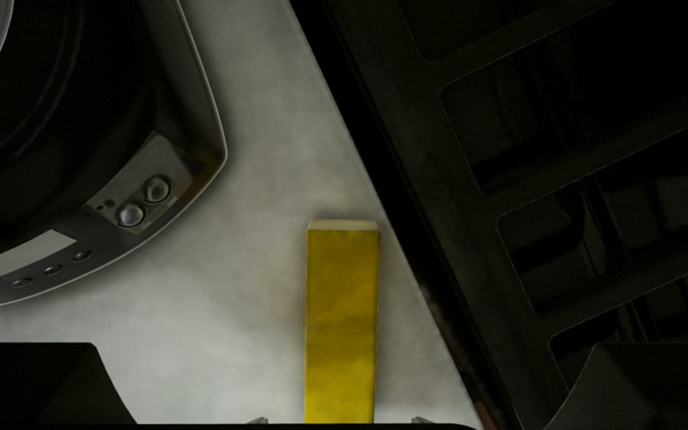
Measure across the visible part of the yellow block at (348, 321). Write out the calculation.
True size ≈ 2.8 cm
Edge pixels: (305, 320), (377, 322)
Size in pixels = √((377 − 305)² + (322 − 320)²) = 72 px
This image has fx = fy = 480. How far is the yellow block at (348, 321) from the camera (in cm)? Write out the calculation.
Depth = focal length × true size / size in pixels = 480 × 2.8 / 72 = 18.7 cm
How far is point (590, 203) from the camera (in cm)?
21.6
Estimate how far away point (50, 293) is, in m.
0.210
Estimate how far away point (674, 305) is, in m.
0.248
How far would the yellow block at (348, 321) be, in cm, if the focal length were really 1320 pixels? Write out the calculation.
Depth = focal length × true size / size in pixels = 1320 × 2.8 / 72 = 51.3 cm
